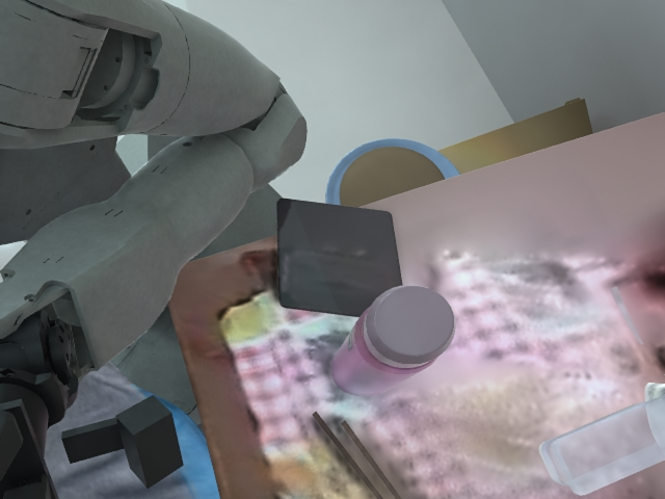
the depth at the dark grey slab at pixel (344, 260)? Round it.
Answer:
29 in
Distance of the spot at pixel (52, 422) from camera < 8.5 in? (yes/no)
Answer:
No
I want to know how far the translucent plastic box at pixel (584, 465) is from the camera. Round it.
Answer:
23 in
How far off is the chopsticks at pixel (342, 448) from whoever took this picture? Round it.
Answer:
26 in
What is the true 3D distance from the dark grey slab at pixel (344, 260) to the translucent plastic box at pixel (584, 465)? Round it.
Answer:
14 in
How far does the camera sit from the pink thermos bottle at pixel (349, 364)? Round it.
Answer:
22 in
Distance from camera: which is greater, the spot at pixel (16, 324) or the spot at pixel (315, 128)?
Answer:
The spot at pixel (315, 128)
